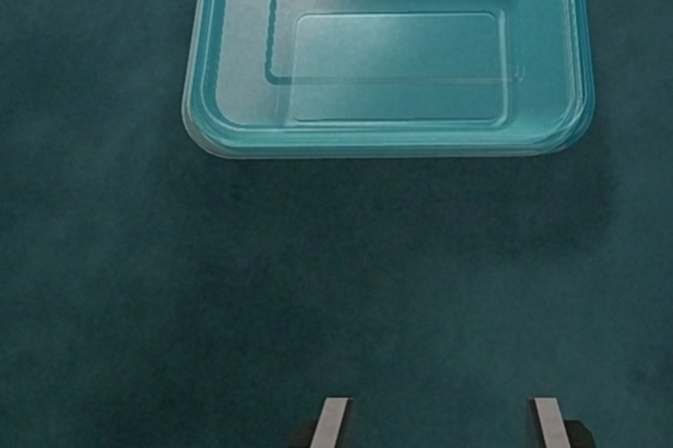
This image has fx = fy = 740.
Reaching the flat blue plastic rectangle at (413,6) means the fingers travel 1.1 centimeters to the left, 9.9 centimeters up and 12.0 centimeters forward.
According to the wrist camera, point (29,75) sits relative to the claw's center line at 6.7 centimeters up.
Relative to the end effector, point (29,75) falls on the left.
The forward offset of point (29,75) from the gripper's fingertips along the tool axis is 16.7 centimeters.
